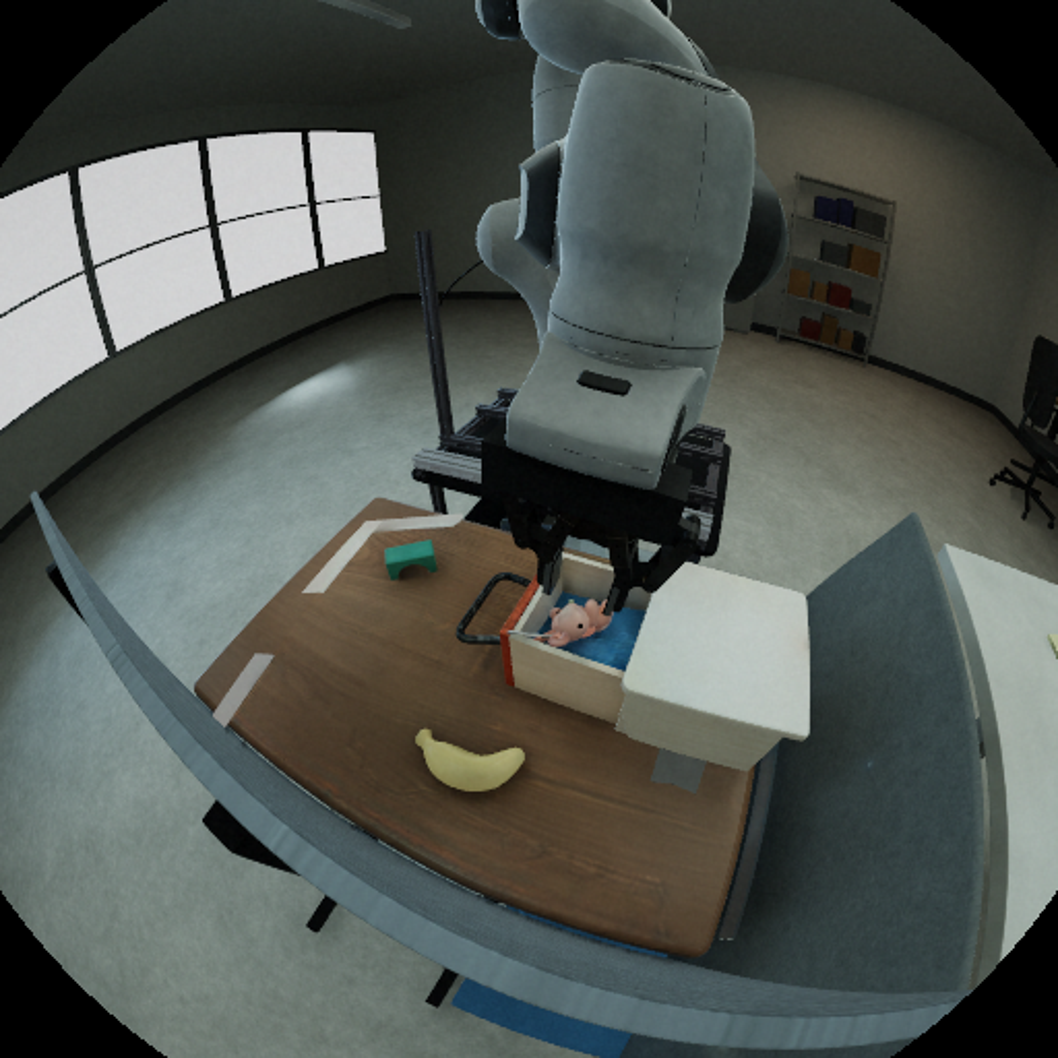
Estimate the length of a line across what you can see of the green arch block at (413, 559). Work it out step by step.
Actual size ≈ 6.1 cm
Endpoints: (386, 565), (435, 555)
Size in pixels = √((435 - 386)² + (565 - 555)²) = 50 px
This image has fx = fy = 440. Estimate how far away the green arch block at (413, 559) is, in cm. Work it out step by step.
Depth = focal length · actual size / size in pixels = 440 · 6.1 / 50 = 53.7 cm
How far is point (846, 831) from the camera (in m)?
0.241
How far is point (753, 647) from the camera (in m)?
0.316
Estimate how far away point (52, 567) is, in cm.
20.7
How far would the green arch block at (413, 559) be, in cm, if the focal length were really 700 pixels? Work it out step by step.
Depth = focal length · actual size / size in pixels = 700 · 6.1 / 50 = 85.4 cm
